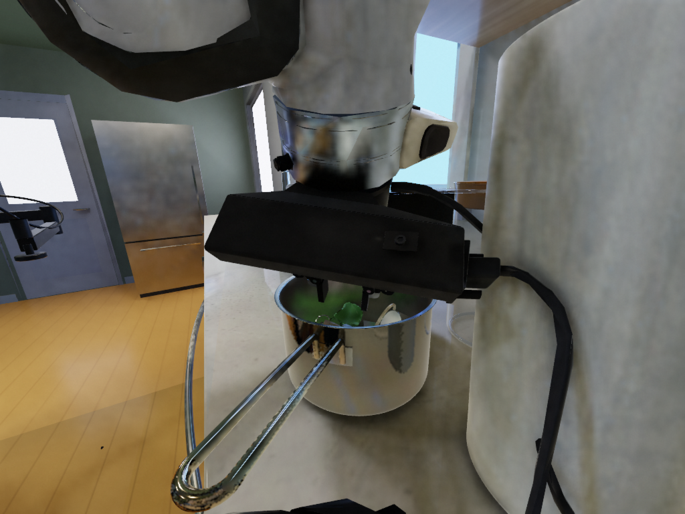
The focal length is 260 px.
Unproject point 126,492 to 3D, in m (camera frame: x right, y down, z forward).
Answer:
(-0.842, 0.915, 1.027)

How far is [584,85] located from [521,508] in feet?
0.753

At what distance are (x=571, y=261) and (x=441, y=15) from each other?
55.9cm

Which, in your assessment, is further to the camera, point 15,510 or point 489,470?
point 15,510

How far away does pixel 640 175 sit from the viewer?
0.099 metres

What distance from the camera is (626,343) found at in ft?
0.373

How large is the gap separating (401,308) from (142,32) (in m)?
0.330

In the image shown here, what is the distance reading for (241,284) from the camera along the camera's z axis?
60.1 centimetres

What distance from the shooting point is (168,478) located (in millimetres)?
1068

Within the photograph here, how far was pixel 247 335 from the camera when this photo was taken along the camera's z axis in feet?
1.289

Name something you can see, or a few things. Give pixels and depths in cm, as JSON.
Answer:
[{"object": "green utensil", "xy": [349, 310], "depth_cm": 36.4}]

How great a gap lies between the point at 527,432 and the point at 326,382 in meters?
0.145

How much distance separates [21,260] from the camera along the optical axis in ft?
1.430

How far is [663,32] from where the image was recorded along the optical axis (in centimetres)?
8.9

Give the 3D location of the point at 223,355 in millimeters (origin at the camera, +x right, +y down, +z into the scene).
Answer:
(-158, 130, 348)

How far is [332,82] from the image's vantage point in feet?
0.427

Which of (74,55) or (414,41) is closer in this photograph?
(74,55)

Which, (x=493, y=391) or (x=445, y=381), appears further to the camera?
(x=445, y=381)
